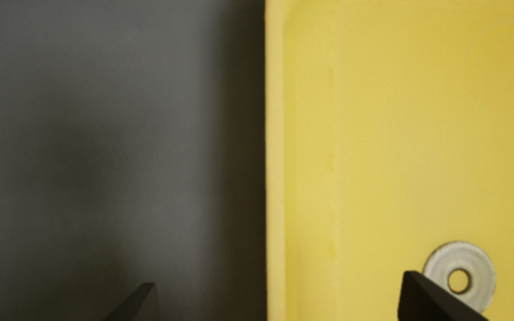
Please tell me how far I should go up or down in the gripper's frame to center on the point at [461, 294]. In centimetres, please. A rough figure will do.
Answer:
Go 6 centimetres down.
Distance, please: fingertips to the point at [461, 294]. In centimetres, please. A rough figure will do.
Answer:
11 centimetres in a straight line.
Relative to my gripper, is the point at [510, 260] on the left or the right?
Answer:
Right.
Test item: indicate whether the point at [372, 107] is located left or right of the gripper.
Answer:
That's right.
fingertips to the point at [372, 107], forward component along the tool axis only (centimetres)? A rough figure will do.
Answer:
The point at [372, 107]: 9 centimetres.
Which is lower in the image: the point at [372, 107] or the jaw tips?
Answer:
In the image, the jaw tips appear lower than the point at [372, 107].
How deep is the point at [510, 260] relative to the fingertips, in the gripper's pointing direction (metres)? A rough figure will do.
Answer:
I'd say 0.07 metres.
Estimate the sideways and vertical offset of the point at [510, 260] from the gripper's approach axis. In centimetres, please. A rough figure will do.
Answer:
The gripper should go 10 centimetres right and 5 centimetres down.
